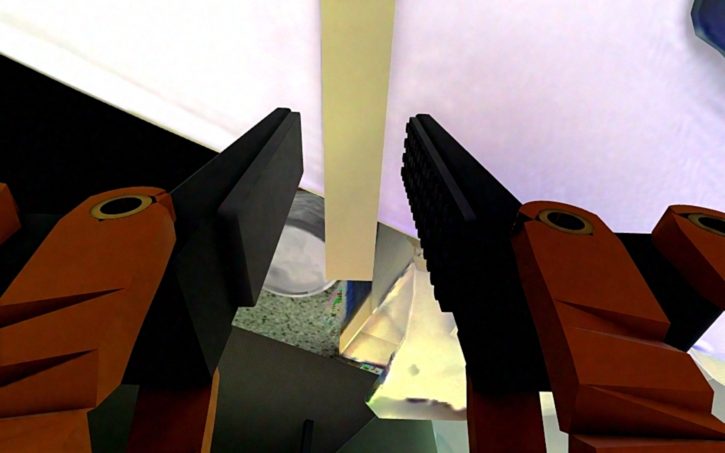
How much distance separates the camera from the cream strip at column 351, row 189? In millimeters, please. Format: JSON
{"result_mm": 145}
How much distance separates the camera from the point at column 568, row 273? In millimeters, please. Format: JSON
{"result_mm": 30}
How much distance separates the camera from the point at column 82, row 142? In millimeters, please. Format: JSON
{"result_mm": 471}
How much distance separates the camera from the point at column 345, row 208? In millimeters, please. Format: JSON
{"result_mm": 150}
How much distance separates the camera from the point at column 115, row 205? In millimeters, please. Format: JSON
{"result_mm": 38}
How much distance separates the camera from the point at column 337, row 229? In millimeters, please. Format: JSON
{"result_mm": 156}
